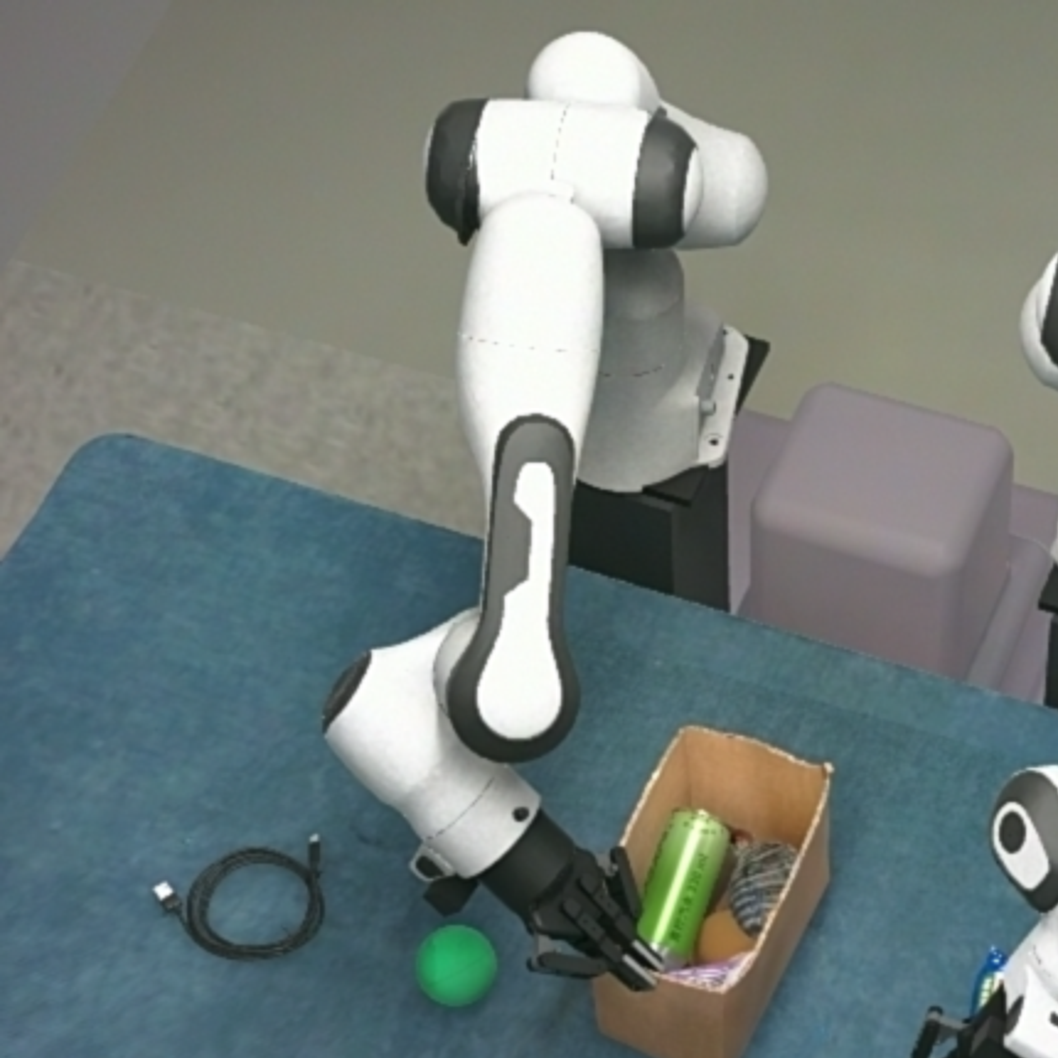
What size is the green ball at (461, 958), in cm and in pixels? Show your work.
True size ~ 6.5 cm
Opposite edges: (427, 993), (483, 937)
Apparent size = sqrt((483 - 427)**2 + (993 - 937)**2) = 79 px
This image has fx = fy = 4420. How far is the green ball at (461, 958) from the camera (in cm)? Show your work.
Depth = focal length * true size / apparent size = 4420 * 6.5 / 79 = 363.7 cm
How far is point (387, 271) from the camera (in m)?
5.180
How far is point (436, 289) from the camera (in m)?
5.163
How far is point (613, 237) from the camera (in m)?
3.421
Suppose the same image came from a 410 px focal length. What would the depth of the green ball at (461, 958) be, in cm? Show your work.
Depth = focal length * true size / apparent size = 410 * 6.5 / 79 = 33.7 cm
